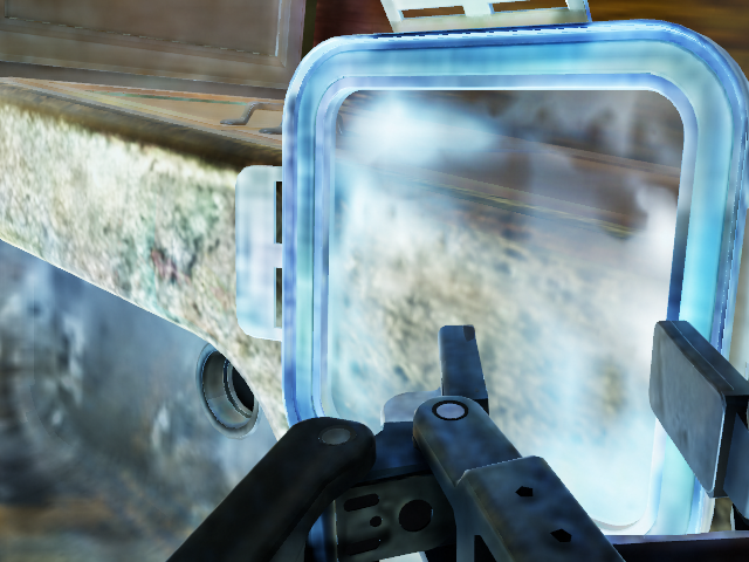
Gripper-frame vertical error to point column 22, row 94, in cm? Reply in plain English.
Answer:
For the arm to point straight at point column 22, row 94, its up/down shift in gripper coordinates is 3.3cm up.
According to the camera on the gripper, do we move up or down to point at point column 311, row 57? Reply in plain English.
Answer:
Pointing the TCP at point column 311, row 57 means moving it in the image up.
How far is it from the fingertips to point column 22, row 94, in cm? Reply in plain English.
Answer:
Measured at the fingertips, my distance to point column 22, row 94 is 39.9cm.
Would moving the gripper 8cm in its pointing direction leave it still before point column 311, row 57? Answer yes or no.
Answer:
Yes
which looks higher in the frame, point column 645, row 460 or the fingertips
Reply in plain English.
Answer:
The fingertips are higher in the frame.
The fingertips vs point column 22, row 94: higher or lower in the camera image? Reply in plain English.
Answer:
The fingertips are lower in the camera image.
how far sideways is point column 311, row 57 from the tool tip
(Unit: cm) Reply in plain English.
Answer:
To line the gripper up with point column 311, row 57, it needs to move 6.9cm to the left.
